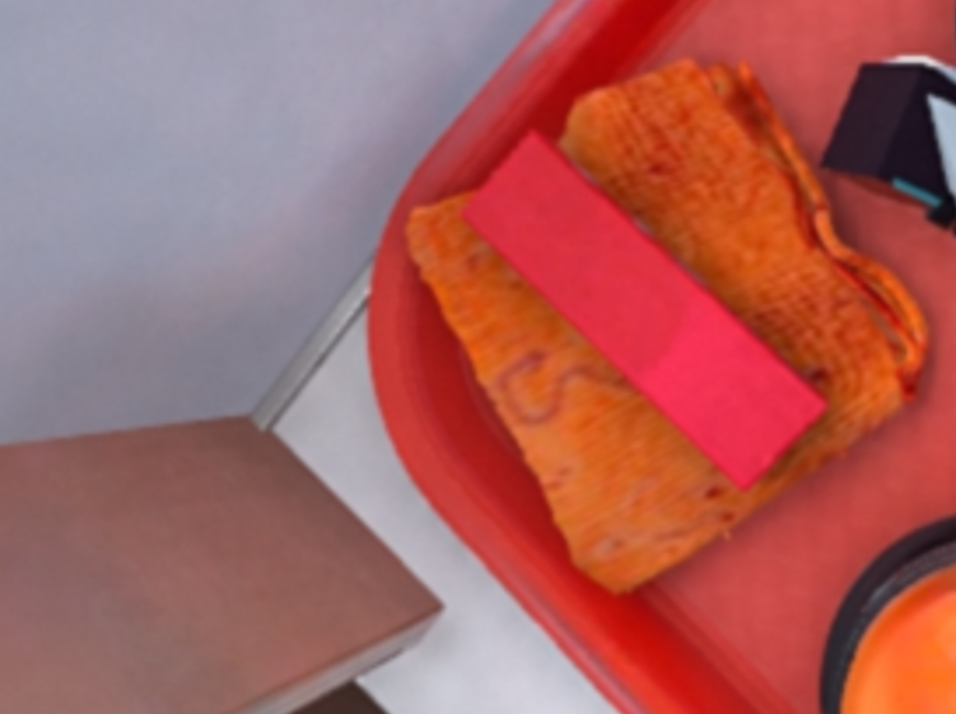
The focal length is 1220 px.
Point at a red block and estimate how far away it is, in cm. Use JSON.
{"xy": [572, 246], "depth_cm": 25.8}
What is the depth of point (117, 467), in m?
0.258
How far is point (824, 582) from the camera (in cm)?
26.8
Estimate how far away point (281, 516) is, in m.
0.287
